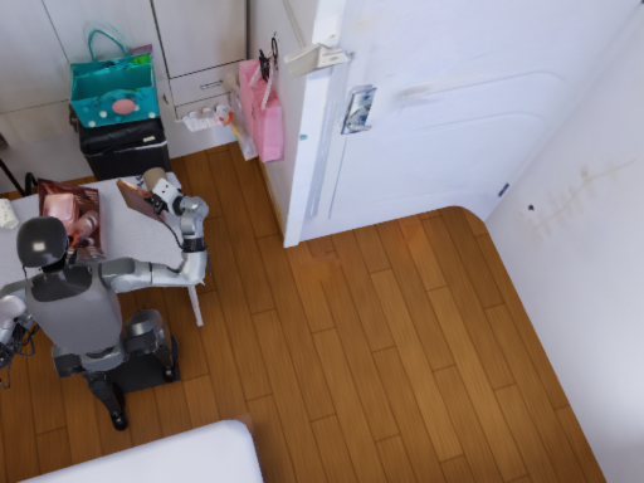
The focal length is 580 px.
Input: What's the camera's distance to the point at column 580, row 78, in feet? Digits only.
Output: 6.9
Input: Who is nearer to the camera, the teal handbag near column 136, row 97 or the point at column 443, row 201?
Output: teal handbag near column 136, row 97
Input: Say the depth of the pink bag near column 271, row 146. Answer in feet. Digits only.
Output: 7.6
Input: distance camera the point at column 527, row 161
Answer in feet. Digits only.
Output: 8.3
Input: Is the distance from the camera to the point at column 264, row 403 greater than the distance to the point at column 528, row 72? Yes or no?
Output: Yes
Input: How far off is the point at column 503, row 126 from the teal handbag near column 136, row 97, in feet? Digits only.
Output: 4.9
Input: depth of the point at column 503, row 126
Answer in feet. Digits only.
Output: 8.0
